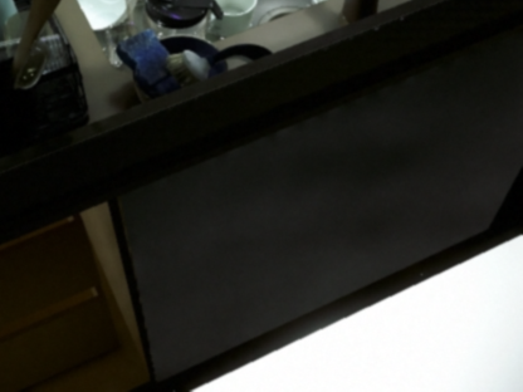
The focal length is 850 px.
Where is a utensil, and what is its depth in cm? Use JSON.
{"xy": [29, 74], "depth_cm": 100.9}
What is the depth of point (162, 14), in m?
1.242
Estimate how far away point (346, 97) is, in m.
1.188
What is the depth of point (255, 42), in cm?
124.3
